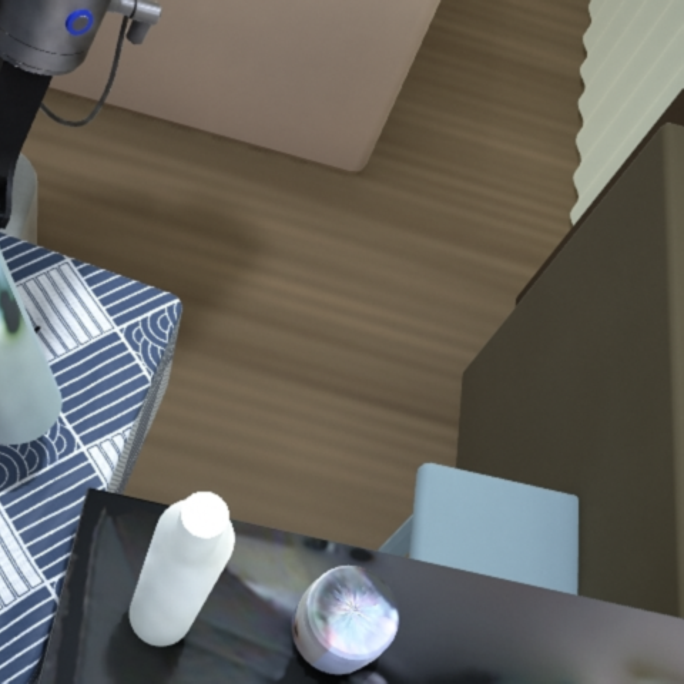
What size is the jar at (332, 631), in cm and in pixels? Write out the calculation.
Real span ≈ 7.4 cm
Edge pixels: (305, 659), (383, 581)
Span in pixels = √((383 - 305)² + (659 - 581)²) = 110 px
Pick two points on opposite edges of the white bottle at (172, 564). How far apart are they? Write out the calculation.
Real span ≈ 4.0 cm
Edge pixels: (148, 552), (213, 584)
Span in pixels = √((213 - 148)² + (584 - 552)²) = 72 px
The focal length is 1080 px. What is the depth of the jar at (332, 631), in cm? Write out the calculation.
Depth = focal length · real span / span in pixels = 1080 · 7.4 / 110 = 72.7 cm
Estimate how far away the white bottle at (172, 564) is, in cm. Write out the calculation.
Depth = focal length · real span / span in pixels = 1080 · 4.0 / 72 = 60.0 cm
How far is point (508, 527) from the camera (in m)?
1.184
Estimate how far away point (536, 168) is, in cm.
203.1
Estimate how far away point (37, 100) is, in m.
0.528
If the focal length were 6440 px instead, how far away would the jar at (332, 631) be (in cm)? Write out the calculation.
Depth = focal length · real span / span in pixels = 6440 · 7.4 / 110 = 433.2 cm
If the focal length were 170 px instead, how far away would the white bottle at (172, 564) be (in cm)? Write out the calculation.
Depth = focal length · real span / span in pixels = 170 · 4.0 / 72 = 9.4 cm
